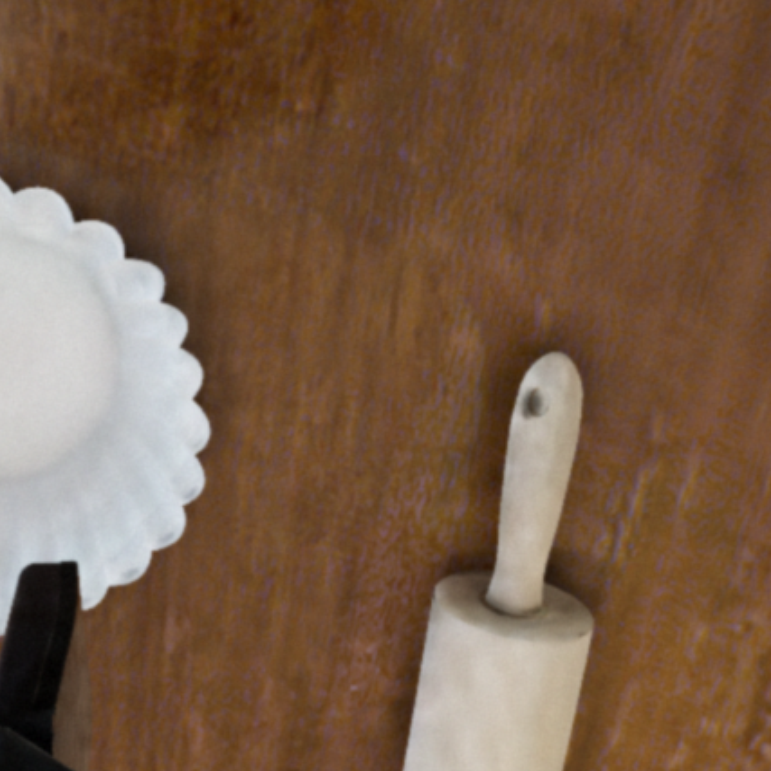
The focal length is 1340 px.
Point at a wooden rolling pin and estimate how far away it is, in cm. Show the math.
Location: (504, 714)
Endpoints: (426, 632), (586, 660)
Apparent size = √((586 - 426)² + (660 - 632)²) = 162 px
True size ≈ 5.7 cm
Depth = focal length · true size / apparent size = 1340 · 5.7 / 162 = 47.1 cm
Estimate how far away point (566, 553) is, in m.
0.510
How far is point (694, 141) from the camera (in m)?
0.457
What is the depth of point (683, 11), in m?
0.441
